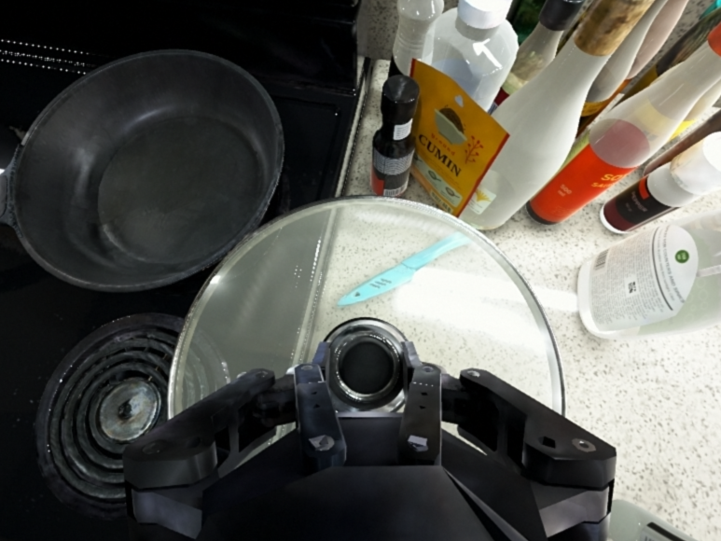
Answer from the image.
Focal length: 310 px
1. For this image, is the camera closer to the sauce bottle at pixel <625, 149> or not, when compared with the frosted glass bottle at pixel <594, 40>?
(A) Yes
(B) No
B
2. distance camera the spot at <23, 469>
(A) 0.185 m
(B) 0.115 m
(C) 0.297 m
C
3. How much more remote from the camera is the spot at <661, 376> than the spot at <179, 488>?
(A) 0.628 m
(B) 0.416 m
(C) 0.275 m
(D) 0.182 m
C
4. depth from camera for the pan at pixel <198, 125>
(A) 0.244 m
(B) 0.595 m
(C) 0.381 m
(D) 0.929 m
C
5. What's the depth to the spot at <658, 464>?
(A) 0.333 m
(B) 0.599 m
A
6. Tell me by how much the spot at <584, 146> is farther from the camera than the spot at <561, 454>.
(A) 0.225 m
(B) 0.469 m
A
